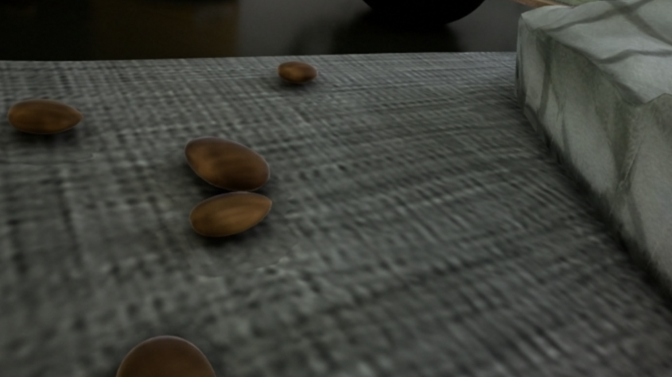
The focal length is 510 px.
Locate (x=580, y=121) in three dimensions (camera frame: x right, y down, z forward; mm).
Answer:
(74, -20, 151)

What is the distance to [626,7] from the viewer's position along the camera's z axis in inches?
6.84

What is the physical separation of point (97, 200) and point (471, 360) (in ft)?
0.281

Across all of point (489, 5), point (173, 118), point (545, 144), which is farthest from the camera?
point (489, 5)

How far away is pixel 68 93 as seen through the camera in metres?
0.158

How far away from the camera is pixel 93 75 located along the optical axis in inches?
6.76

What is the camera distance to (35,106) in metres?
0.129

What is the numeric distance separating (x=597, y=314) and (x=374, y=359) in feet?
0.173

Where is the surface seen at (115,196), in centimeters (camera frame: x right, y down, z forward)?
(-4.9, 0.2, 11.7)

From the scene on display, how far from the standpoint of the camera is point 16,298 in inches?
3.48

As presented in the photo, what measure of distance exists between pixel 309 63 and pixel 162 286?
5.60 inches

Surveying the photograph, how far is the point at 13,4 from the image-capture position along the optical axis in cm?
22.7

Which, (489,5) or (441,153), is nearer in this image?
(441,153)

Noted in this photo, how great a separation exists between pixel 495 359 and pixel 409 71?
0.162 metres

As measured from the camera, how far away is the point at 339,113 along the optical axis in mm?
177

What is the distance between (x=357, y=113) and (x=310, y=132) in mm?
26

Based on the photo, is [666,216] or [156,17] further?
[156,17]

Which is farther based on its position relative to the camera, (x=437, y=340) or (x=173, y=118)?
(x=173, y=118)

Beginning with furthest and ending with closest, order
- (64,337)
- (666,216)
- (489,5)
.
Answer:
(489,5) → (666,216) → (64,337)

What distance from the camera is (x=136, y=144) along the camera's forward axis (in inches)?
5.44

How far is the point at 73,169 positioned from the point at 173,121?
0.117ft

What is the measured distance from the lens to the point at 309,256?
10.9 centimetres

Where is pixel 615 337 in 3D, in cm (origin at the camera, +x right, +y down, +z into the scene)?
(5.7, 3.1, 10.0)
